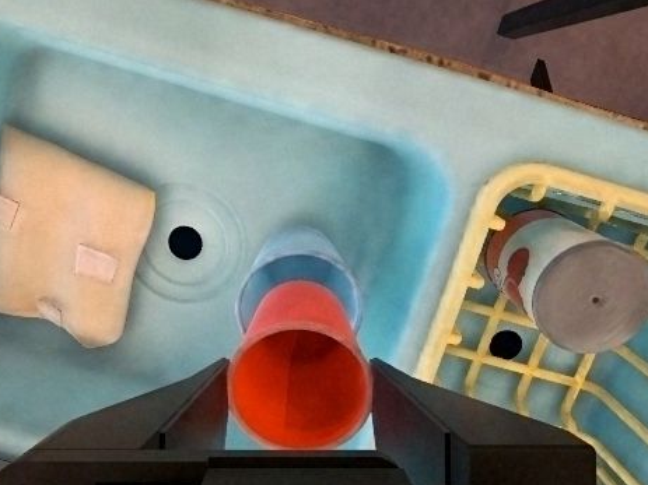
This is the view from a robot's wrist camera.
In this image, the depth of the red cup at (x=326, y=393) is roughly 18.5 cm.
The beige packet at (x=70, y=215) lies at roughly 25.1 cm from the camera.
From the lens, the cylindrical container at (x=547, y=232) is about 23.2 cm away.
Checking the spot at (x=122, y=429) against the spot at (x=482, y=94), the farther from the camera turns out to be the spot at (x=482, y=94).
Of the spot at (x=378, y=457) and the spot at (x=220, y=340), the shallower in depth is the spot at (x=378, y=457).
